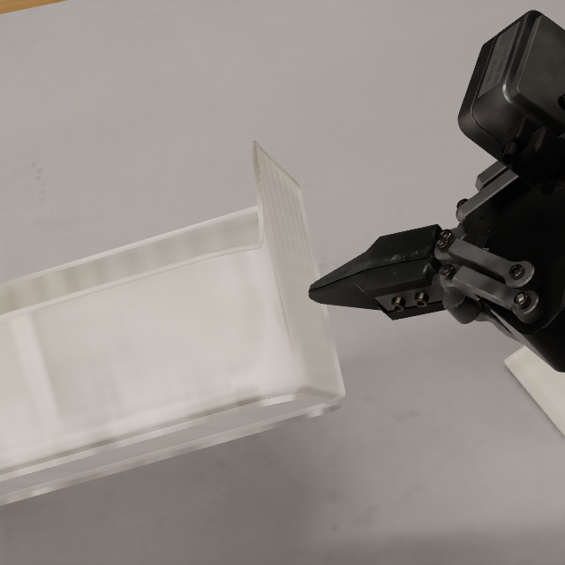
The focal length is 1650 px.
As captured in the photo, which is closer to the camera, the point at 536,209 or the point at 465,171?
the point at 536,209

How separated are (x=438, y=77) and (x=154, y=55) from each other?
15.9 cm

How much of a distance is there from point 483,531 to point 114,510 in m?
0.16

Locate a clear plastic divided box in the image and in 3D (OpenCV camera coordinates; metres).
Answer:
(79, 397), at (-0.069, 0.039, 0.559)

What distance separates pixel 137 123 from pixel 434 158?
6.40 inches

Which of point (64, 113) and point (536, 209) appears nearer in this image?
point (536, 209)

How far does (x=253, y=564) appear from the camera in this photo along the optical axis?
2.238 feet

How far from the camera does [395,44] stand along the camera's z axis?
2.744 feet

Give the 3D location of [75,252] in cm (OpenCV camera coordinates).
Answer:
(-10.2, -1.5, 80.9)

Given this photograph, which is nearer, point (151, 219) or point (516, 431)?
point (516, 431)

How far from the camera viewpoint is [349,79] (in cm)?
83.0

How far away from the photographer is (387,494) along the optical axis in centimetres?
68.6

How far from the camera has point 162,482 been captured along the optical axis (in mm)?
717

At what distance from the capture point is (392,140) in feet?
2.62

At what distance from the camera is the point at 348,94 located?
825 mm

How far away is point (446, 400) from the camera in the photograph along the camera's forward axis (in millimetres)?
705

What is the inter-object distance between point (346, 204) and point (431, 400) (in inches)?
4.76

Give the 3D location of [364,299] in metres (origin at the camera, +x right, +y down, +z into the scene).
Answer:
(0.030, 0.006, 0.605)
